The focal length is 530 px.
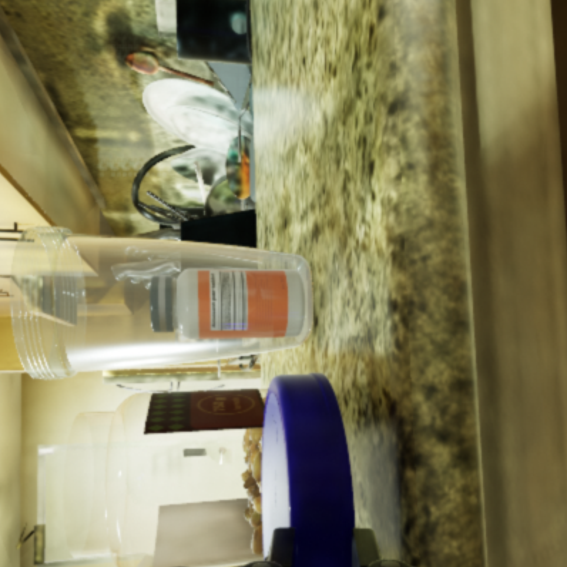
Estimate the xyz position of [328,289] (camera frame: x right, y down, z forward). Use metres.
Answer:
(0.029, 0.005, 0.330)

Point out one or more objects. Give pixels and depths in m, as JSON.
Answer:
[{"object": "clear plastic container", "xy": [146, 291], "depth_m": 0.333}]

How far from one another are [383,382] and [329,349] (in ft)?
0.321

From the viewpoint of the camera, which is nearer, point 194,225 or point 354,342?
point 354,342

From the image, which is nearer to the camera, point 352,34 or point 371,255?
point 371,255

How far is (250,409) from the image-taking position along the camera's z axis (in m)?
0.401

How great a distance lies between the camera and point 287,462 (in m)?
0.180

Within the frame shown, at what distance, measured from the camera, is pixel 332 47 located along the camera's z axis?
12.74 inches

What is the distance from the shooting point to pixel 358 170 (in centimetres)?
27.1

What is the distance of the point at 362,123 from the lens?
0.265 meters

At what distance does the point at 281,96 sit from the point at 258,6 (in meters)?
0.237

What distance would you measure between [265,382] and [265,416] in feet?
1.258

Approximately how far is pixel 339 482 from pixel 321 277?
0.190 metres

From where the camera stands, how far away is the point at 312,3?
1.240 ft

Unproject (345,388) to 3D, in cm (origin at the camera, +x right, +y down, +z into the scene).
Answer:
(3.5, 5.9, 29.0)

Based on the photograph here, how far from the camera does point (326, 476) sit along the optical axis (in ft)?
0.572

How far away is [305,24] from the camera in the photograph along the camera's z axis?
0.401 meters

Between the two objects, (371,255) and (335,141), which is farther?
(335,141)
